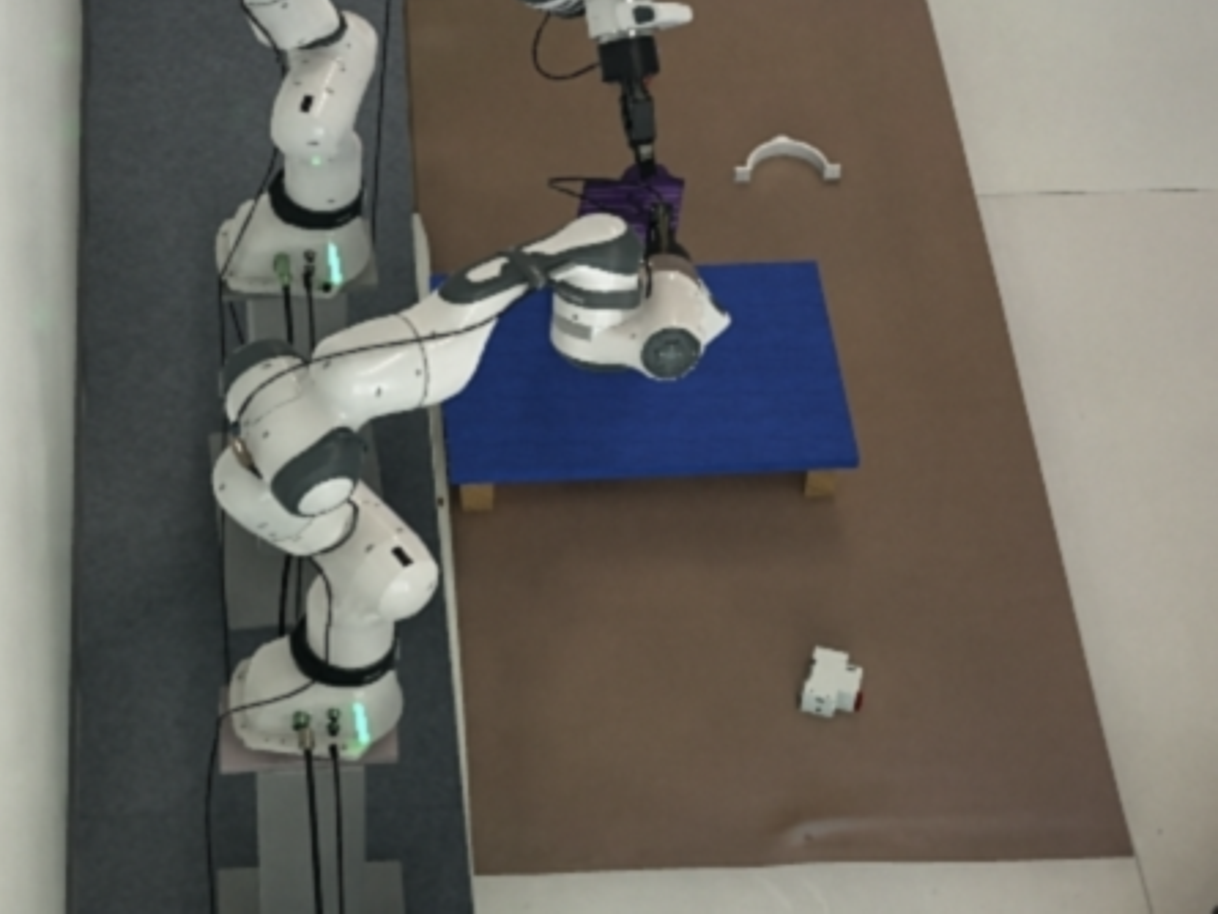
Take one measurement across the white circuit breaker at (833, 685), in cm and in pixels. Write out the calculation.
Physical size: about 8.6 cm
Edges: (826, 716), (842, 651)
Apparent size = sqrt((842 - 826)^2 + (716 - 651)^2) = 67 px
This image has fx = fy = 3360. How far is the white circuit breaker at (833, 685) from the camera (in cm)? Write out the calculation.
Depth = focal length * physical size / apparent size = 3360 * 8.6 / 67 = 431.3 cm
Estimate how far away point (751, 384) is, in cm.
448.2
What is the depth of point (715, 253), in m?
4.789
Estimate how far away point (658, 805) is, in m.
4.130
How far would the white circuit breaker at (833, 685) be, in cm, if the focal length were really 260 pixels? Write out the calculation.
Depth = focal length * physical size / apparent size = 260 * 8.6 / 67 = 33.4 cm
